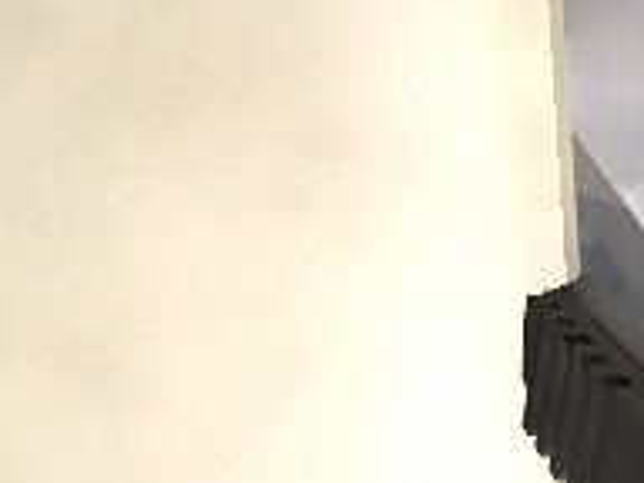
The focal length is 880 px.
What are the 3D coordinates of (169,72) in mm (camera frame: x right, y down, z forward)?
(-15, -16, 86)

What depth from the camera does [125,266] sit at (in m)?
0.085

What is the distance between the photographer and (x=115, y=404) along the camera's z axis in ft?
0.275

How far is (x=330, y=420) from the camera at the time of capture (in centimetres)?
8.5

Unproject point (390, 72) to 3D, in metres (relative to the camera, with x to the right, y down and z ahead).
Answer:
(0.006, -0.016, 0.088)

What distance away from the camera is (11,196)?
0.278ft

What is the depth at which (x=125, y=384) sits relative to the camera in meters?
0.084

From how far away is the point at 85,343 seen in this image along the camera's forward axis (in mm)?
84

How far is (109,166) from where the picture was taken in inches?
3.36

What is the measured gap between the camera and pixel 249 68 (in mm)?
87

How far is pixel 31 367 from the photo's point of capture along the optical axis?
8.4 cm
